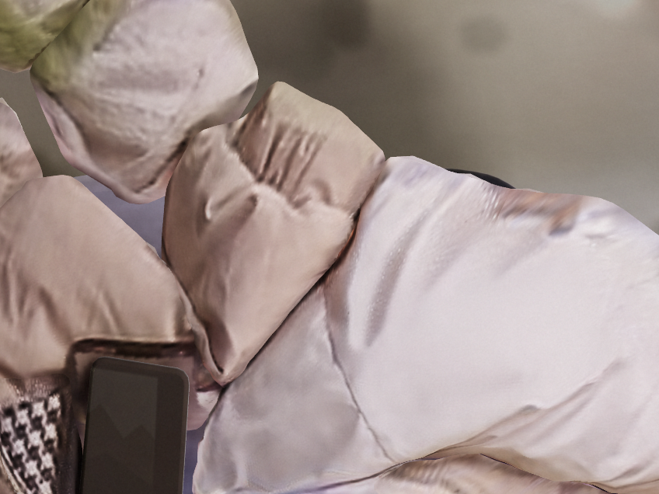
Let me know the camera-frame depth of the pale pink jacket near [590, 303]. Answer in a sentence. The camera is separated from the pale pink jacket near [590, 303] by 1.29 meters.
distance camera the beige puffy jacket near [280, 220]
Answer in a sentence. The depth at the beige puffy jacket near [280, 220] is 1.28 meters.
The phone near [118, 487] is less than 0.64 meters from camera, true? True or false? False
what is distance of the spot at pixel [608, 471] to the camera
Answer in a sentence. The depth at the spot at pixel [608, 471] is 1.32 meters.
